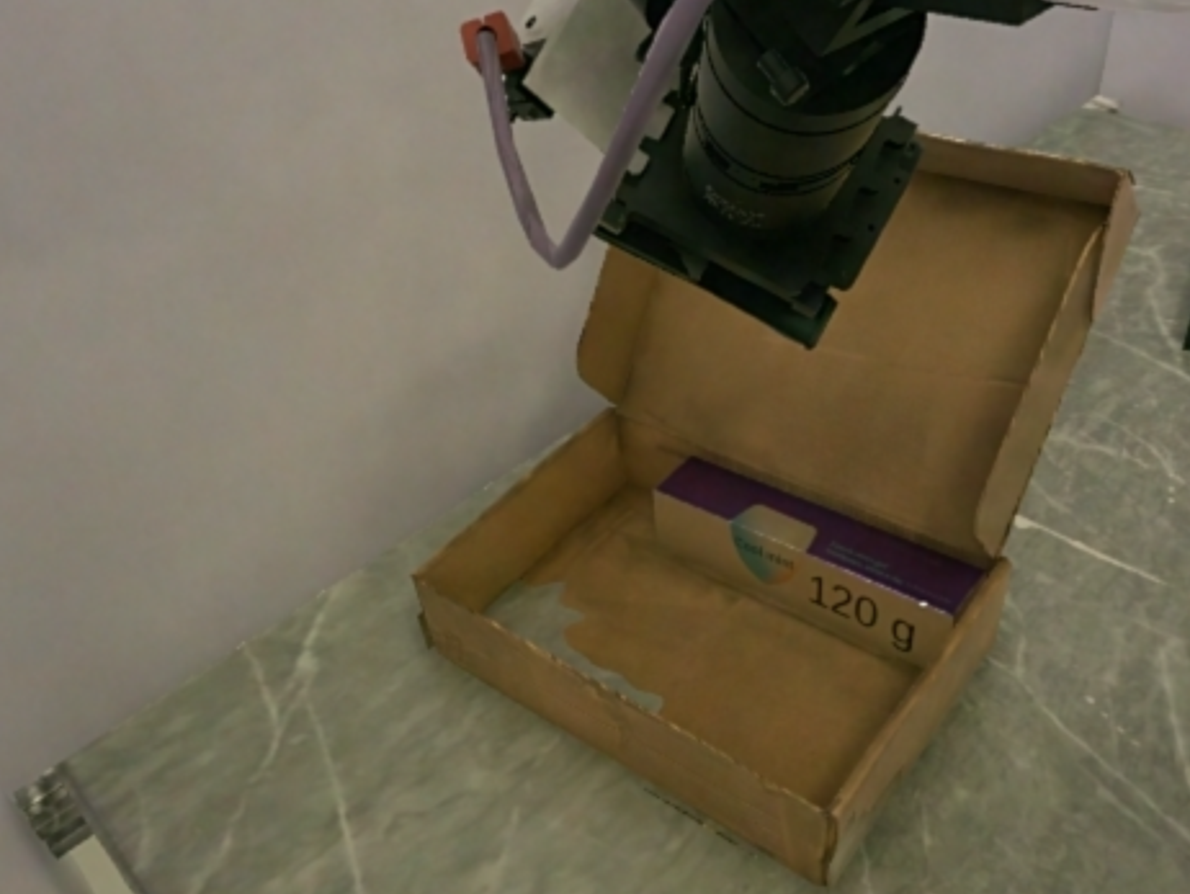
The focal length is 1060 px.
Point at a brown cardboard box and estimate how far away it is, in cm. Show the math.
Location: (758, 684)
Edges: (611, 759), (983, 142)
Size in the image = √((983 - 611)² + (759 - 142)²) = 720 px
Physical size ≈ 35.5 cm
Depth = focal length × physical size / size in the image = 1060 × 35.5 / 720 = 52.3 cm
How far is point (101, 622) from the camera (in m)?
0.595
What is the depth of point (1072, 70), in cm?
109.0
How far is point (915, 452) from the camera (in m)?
0.568
